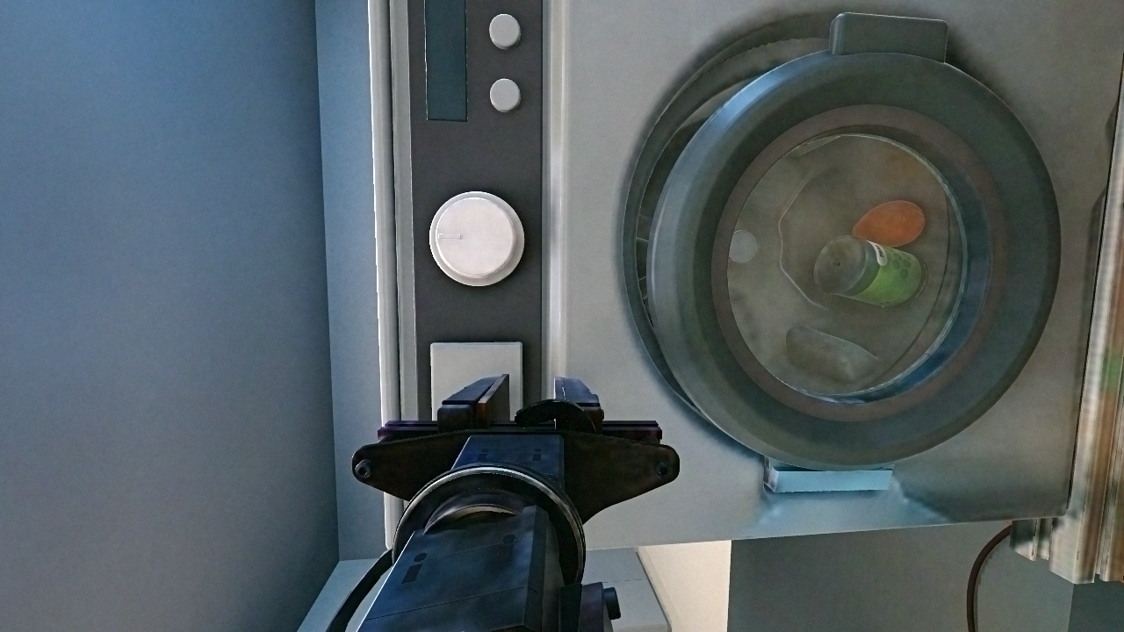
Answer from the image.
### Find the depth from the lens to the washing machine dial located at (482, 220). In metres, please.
~0.215 metres.

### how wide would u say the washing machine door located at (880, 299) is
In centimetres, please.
~22.2 centimetres.

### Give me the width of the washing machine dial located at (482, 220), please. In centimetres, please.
~5.0 centimetres.

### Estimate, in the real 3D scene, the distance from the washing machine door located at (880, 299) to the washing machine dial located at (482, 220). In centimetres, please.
~22.7 centimetres.

